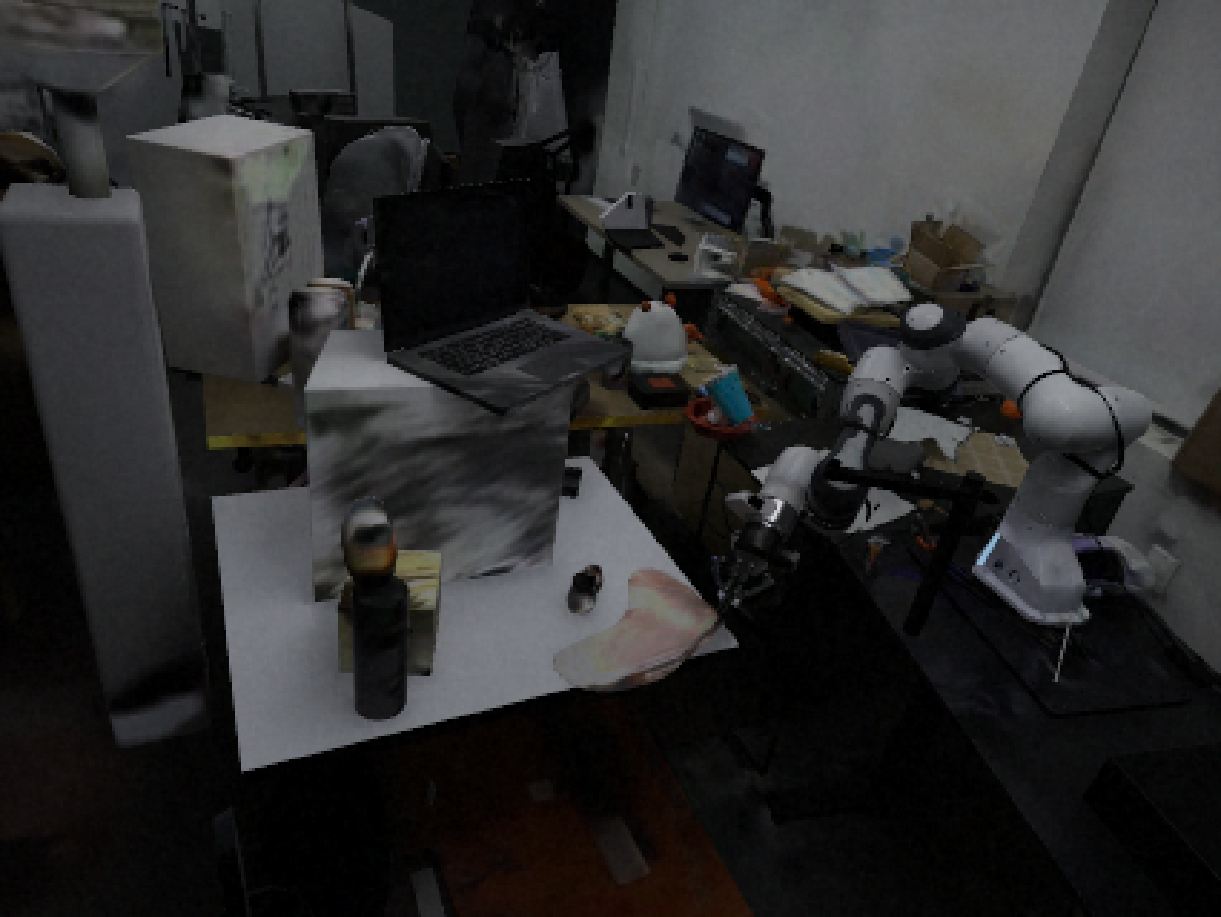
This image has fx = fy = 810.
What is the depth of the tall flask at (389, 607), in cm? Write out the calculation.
Real size ≈ 7.3 cm
Opposite edges: (353, 610), (409, 606)
Apparent size = √((409 - 353)² + (610 - 606)²) = 56 px
Distance = focal length × real size / apparent size = 810 × 7.3 / 56 = 105.6 cm
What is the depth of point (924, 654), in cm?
137.9
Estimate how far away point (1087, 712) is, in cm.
131.0
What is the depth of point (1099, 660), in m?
1.430
